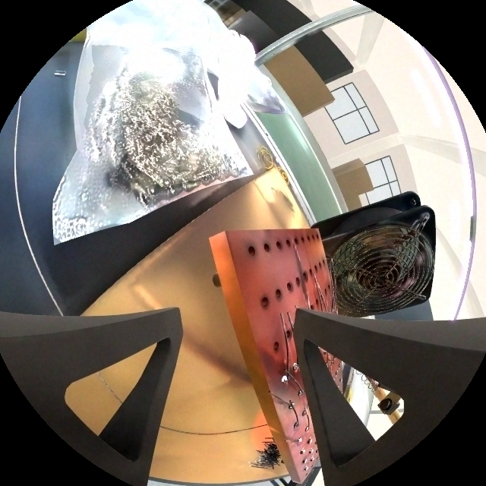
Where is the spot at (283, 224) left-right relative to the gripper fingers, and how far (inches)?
It comes to 2.1 in right.
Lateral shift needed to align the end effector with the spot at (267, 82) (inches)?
1.7 in right, more or less.
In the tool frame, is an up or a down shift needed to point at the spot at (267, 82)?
Move the gripper up.
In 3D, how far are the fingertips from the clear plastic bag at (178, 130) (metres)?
I'd put it at 0.135 m.
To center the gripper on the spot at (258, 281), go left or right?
Confirmed: right.
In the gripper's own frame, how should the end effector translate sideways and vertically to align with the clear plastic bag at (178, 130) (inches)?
It's 1.9 in left and 4.4 in up.
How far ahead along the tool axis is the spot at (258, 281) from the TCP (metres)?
Around 0.030 m forward.
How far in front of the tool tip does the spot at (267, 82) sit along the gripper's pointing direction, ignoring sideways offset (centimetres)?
Roughly 18.9 cm.
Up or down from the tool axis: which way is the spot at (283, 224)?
The gripper should go up.
